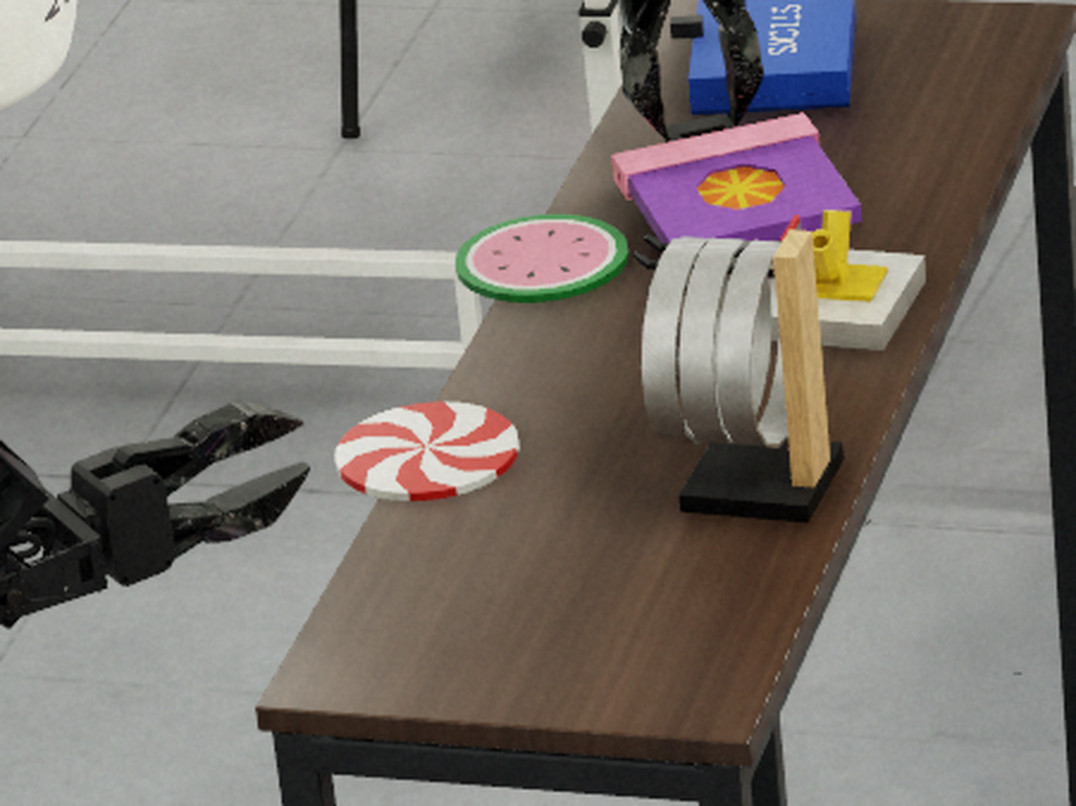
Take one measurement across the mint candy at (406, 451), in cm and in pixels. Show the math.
Physical size ≈ 13.2 cm
Edges: (336, 451), (517, 451)
Size in the image = 517 − 336 = 181 px
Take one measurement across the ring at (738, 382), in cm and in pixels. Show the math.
Physical size ≈ 13.6 cm
Edges: (745, 248), (753, 445)
Size in the image = √((753 − 745)² + (445 − 248)²) = 197 px
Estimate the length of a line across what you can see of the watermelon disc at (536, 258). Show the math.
Physical size ≈ 13.2 cm
Edges: (455, 258), (626, 258)
Size in the image = 626 − 455 = 171 px
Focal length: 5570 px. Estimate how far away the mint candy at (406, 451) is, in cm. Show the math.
Distance from the camera = focal length × physical size ÷ size in the image = 5570 × 13.2 ÷ 181 = 406.2 cm
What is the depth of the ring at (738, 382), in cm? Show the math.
Distance from the camera = focal length × physical size ÷ size in the image = 5570 × 13.6 ÷ 197 = 384.5 cm
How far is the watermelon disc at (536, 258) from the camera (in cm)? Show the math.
Distance from the camera = focal length × physical size ÷ size in the image = 5570 × 13.2 ÷ 171 = 430.0 cm
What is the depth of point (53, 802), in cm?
533.8
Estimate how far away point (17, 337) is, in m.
5.960
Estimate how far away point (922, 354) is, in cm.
404.6
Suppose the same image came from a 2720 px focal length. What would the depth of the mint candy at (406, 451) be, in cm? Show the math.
Distance from the camera = focal length × physical size ÷ size in the image = 2720 × 13.2 ÷ 181 = 198.4 cm
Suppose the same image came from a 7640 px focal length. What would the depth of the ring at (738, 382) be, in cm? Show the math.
Distance from the camera = focal length × physical size ÷ size in the image = 7640 × 13.6 ÷ 197 = 527.4 cm
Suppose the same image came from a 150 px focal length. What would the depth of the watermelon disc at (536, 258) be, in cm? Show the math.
Distance from the camera = focal length × physical size ÷ size in the image = 150 × 13.2 ÷ 171 = 11.6 cm
